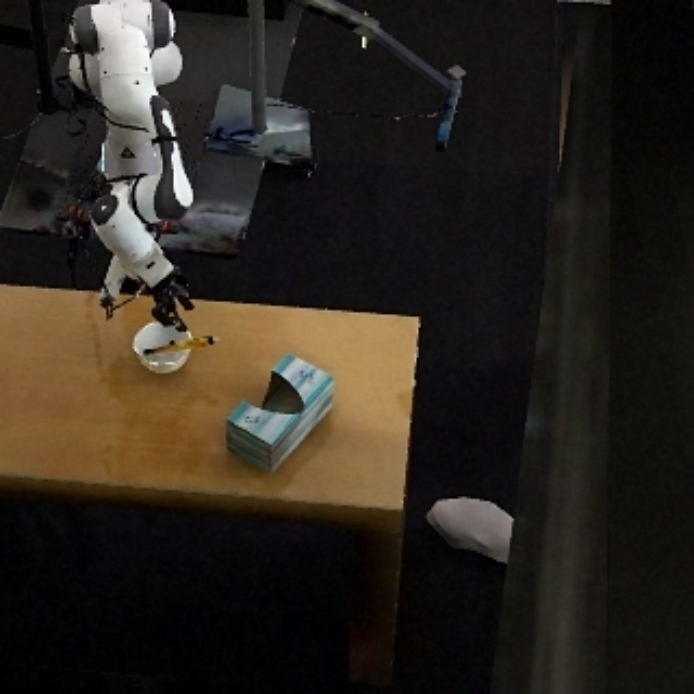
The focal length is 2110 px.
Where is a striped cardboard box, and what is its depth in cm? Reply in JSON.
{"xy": [265, 452], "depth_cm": 437.9}
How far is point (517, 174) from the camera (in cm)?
614.8
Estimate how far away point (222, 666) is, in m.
5.053
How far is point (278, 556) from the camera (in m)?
5.265
